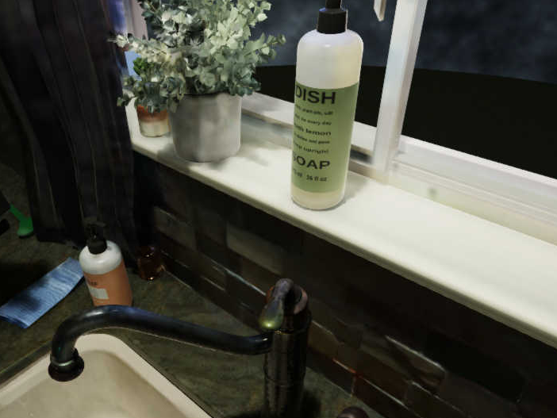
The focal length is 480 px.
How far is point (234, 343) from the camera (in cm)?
51.9
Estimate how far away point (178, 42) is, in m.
0.516
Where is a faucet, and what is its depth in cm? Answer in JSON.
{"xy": [293, 370], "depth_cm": 54.5}
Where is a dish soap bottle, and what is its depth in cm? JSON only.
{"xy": [318, 66], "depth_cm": 44.3}
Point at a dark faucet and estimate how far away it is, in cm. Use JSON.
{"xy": [278, 312], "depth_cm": 40.4}
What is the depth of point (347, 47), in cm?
43.4
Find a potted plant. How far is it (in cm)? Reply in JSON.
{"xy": [200, 81], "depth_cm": 55.3}
